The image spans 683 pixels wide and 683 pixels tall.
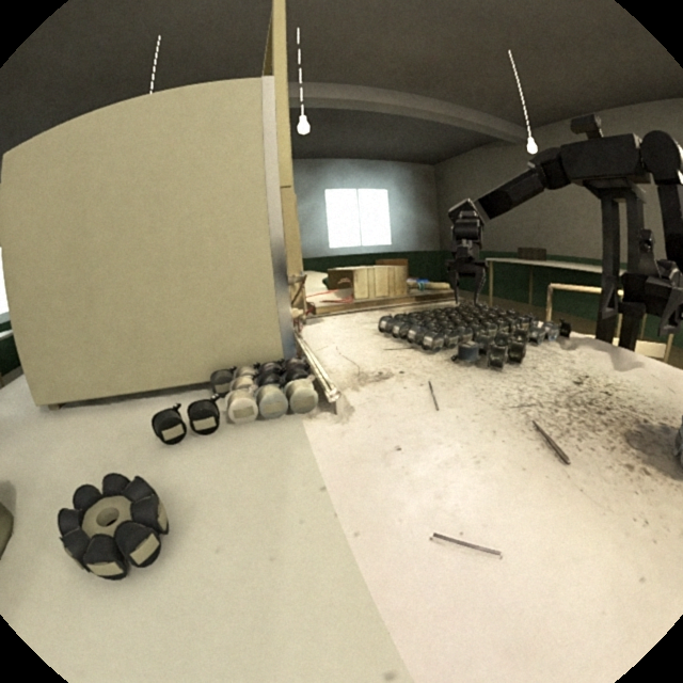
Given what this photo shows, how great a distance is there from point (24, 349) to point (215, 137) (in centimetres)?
41.3

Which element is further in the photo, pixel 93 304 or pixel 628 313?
pixel 628 313

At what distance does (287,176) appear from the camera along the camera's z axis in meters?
0.607

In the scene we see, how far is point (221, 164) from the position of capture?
0.305 meters

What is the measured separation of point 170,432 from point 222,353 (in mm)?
139

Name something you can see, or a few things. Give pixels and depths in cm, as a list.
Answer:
- coil [173, 432]: 25.1 cm
- black beige wheel [111, 548]: 11.0 cm

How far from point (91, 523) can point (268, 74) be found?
1.641 metres

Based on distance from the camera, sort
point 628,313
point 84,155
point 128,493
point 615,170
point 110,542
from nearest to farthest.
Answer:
point 110,542, point 128,493, point 84,155, point 628,313, point 615,170

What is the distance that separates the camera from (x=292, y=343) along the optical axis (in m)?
0.390

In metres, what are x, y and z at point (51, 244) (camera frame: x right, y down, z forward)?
(-0.388, -0.129, 0.255)

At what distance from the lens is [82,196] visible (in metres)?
0.255

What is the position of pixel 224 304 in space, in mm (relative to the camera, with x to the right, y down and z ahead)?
(-145, -46, 353)

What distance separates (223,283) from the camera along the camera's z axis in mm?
346

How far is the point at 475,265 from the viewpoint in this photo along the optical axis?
0.631 meters

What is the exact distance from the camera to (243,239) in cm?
33.9

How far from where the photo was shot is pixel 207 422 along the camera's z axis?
0.269 m

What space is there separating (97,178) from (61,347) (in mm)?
234

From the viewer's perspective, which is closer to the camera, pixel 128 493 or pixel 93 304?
pixel 128 493
